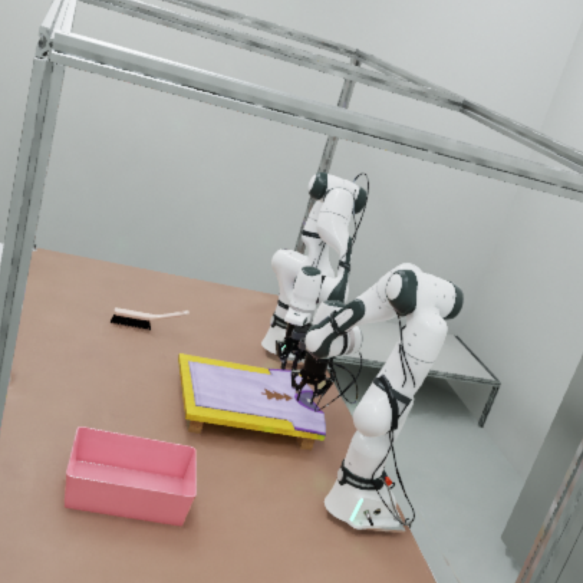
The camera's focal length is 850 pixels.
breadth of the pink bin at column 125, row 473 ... 1.1 feet
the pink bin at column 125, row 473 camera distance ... 7.5 feet
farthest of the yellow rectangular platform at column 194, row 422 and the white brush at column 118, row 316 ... the white brush
